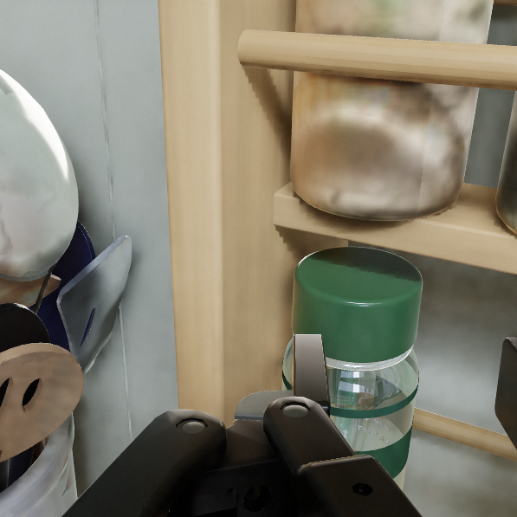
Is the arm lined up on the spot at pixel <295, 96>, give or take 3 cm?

No

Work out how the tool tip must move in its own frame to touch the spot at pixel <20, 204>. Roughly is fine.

Using the gripper's own axes, the move from the fingertips to the spot at pixel <20, 204> is 12 cm left, 3 cm up and 6 cm forward.

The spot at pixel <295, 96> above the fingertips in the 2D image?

Yes.

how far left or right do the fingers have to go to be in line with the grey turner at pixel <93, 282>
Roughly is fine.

Measured left/right from the fingertips, the grey turner at pixel <93, 282> sits 11 cm left.

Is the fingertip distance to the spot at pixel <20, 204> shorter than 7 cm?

No

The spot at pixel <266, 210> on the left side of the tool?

Yes

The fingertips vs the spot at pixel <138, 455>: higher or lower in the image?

In the image, the fingertips appear higher than the spot at pixel <138, 455>.

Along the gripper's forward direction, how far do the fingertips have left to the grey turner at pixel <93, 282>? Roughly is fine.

Along where the gripper points, the separation between its tips and the grey turner at pixel <93, 282> is 11 cm.

